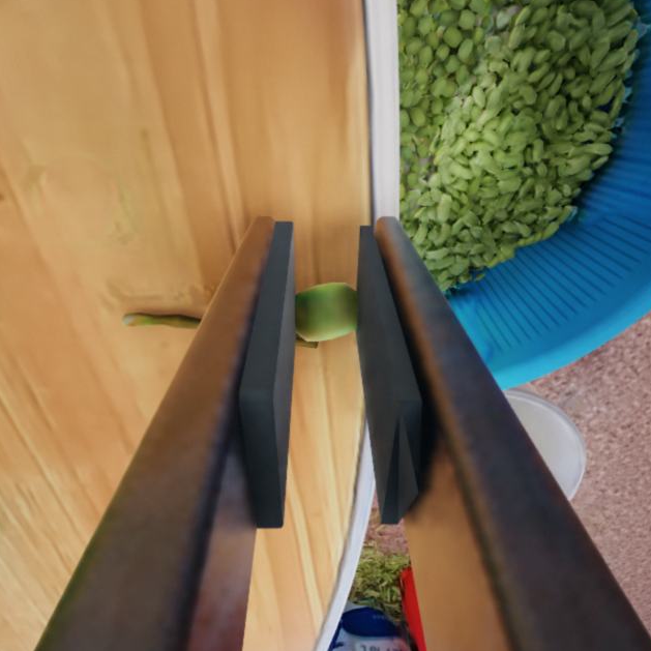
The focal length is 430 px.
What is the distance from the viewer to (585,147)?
34.2 centimetres

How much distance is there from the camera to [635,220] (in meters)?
0.316

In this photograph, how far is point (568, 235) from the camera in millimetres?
359

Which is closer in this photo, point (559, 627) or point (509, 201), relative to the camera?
point (559, 627)

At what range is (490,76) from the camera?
0.324 m

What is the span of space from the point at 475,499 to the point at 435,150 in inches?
14.43

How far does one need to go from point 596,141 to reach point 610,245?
0.284ft

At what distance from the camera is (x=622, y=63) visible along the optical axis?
31.4cm

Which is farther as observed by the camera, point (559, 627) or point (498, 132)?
point (498, 132)

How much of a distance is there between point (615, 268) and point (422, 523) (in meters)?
0.352

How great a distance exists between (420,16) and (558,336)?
253 mm

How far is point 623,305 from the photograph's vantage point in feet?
0.992

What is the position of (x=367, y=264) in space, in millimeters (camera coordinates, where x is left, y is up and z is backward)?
(-6, 9, -62)

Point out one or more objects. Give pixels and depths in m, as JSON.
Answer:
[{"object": "twig", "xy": [148, 320], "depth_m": 0.094}, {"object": "pale green loose bean", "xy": [327, 302], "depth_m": 0.075}]

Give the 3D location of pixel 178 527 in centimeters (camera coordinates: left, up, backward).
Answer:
(0.9, -1.3, -2.7)

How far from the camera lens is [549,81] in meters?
0.322

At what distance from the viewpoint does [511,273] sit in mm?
382

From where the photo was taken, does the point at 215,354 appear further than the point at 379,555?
No
